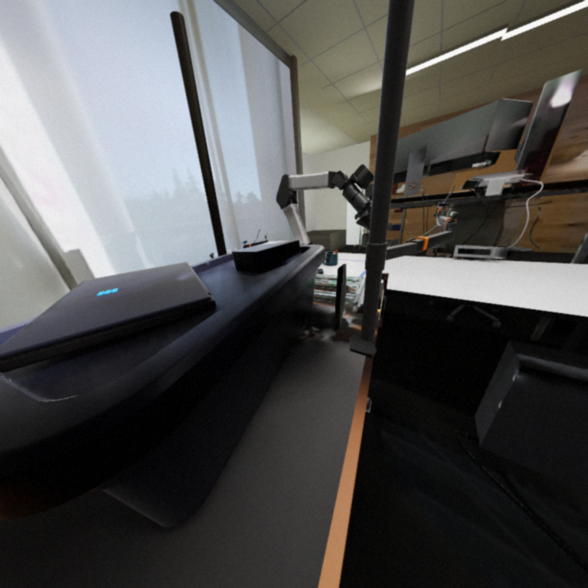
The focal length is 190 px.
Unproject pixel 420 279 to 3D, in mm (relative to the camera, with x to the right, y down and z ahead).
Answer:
(697, -78, 1031)

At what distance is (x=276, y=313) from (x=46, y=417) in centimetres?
21.2

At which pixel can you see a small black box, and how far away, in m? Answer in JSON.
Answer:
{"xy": [254, 259], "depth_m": 0.436}

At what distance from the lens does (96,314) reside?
0.25 m

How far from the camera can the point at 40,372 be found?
199 millimetres

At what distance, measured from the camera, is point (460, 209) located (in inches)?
76.28

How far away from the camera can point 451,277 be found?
1.03 metres

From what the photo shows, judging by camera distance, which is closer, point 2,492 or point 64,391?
point 2,492

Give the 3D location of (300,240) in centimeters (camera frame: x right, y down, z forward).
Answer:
(3.1, -25.7, 90.5)

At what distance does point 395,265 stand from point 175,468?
1.45 m

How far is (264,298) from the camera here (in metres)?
0.25

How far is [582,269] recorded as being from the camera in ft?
3.24

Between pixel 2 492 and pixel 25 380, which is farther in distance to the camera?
pixel 25 380

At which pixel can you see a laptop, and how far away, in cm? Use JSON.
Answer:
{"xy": [98, 318], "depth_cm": 24.0}

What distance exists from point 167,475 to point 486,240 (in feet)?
8.86

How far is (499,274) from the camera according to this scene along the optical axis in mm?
1011

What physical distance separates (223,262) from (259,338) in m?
0.45

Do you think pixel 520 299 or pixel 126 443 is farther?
pixel 520 299

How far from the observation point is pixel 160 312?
9.86 inches
